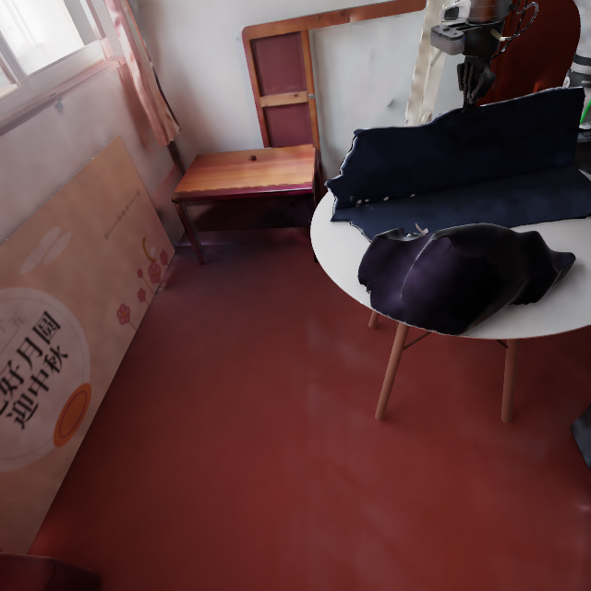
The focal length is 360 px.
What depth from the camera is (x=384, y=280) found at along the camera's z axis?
748 mm

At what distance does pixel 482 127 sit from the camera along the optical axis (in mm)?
931

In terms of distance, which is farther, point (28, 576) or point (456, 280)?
point (28, 576)

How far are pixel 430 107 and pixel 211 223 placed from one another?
130.3 cm

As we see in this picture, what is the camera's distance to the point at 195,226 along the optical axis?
2.03m

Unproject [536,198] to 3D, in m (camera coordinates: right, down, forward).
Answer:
(0.637, -0.258, 0.961)

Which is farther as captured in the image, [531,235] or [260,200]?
[260,200]

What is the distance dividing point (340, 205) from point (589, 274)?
599mm

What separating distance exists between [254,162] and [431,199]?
4.187 ft

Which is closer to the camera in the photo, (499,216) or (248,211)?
(499,216)

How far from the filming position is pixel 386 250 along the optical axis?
0.74 meters

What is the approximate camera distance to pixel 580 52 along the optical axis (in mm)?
1040

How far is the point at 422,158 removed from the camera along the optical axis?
0.98 metres

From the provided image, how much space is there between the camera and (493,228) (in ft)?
2.27

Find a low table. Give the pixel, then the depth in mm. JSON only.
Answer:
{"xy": [201, 201], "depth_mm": 1904}

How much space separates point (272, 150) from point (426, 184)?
1.29 metres

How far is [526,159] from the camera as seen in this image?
3.338ft

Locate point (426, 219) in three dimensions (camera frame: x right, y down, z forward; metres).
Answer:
(0.346, -0.202, 0.961)
